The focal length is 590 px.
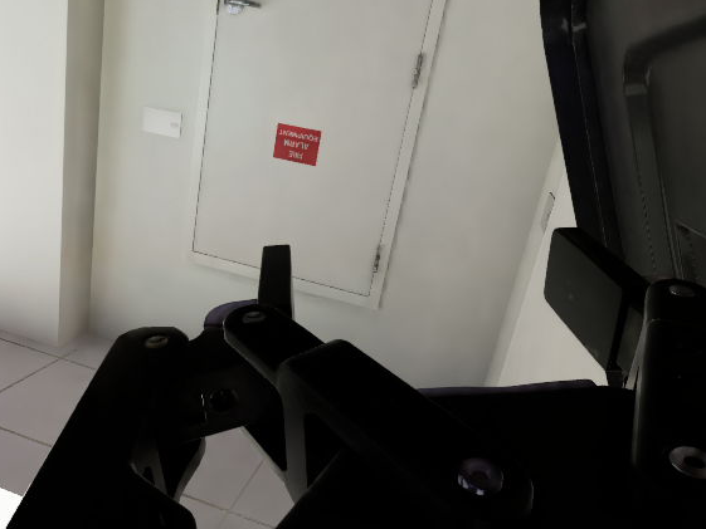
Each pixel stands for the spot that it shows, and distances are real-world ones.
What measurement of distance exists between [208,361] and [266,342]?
0.046ft

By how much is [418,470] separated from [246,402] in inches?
2.02

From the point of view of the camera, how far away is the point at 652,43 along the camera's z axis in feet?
1.283

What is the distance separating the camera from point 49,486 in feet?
0.239

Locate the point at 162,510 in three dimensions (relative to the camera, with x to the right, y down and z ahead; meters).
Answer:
(-0.024, 0.031, 0.069)

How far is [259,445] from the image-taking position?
112mm

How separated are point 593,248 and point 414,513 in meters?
0.095

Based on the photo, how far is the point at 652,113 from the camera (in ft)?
1.435

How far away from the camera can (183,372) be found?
10.4 cm

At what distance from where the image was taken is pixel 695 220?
413mm

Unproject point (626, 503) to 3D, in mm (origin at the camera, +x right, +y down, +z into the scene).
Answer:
(33, 30, 74)

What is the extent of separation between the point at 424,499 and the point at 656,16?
376 millimetres

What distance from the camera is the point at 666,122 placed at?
0.421 meters

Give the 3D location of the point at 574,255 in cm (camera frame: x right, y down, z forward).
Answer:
(5.3, -0.2, 14.9)

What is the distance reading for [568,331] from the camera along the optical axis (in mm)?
1185

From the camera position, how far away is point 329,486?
0.252 feet
